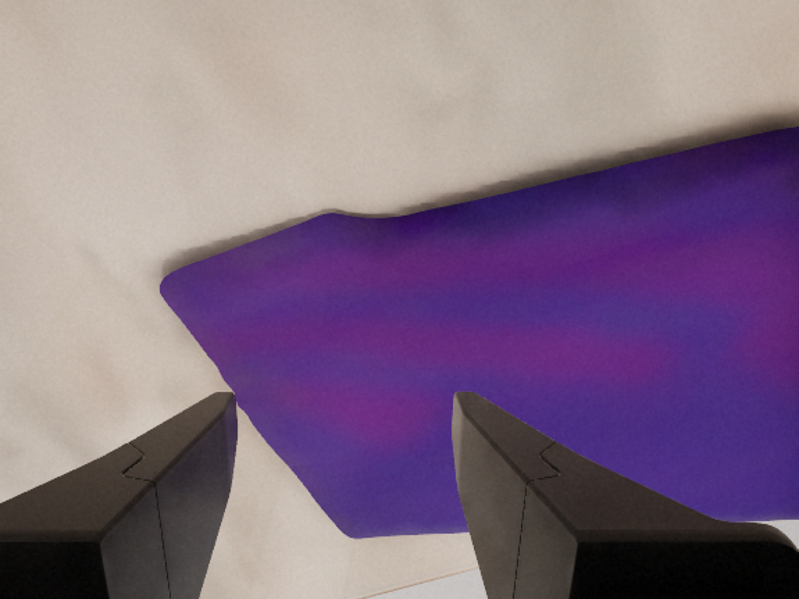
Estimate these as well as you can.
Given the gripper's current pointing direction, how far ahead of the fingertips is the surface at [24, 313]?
20.9 cm.
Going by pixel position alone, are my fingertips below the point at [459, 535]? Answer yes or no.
No.
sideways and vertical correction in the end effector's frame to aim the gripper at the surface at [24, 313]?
14.3 cm to the left, 9.6 cm down.
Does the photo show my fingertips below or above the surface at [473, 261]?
Below.
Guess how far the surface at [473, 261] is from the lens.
33.0 cm.
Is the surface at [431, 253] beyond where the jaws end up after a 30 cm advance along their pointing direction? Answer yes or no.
No.
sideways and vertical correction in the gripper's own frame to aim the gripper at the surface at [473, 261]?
4.3 cm to the right, 3.8 cm down.
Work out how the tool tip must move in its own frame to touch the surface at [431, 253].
2.9 cm to the right, 3.7 cm down, 14.6 cm forward.
